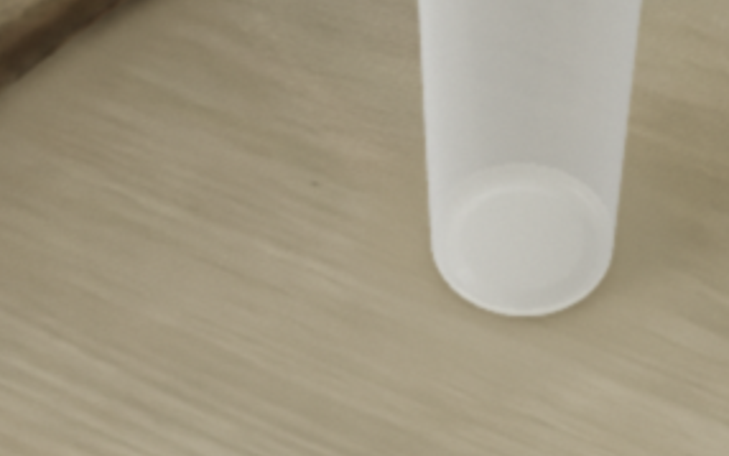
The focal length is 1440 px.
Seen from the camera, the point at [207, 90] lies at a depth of 449 mm.
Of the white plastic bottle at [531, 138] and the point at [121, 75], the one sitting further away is the point at [121, 75].
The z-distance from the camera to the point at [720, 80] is 439 mm.
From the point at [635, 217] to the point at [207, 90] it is 138 mm.
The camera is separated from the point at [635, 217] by 409 mm.
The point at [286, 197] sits 422 mm from the camera.
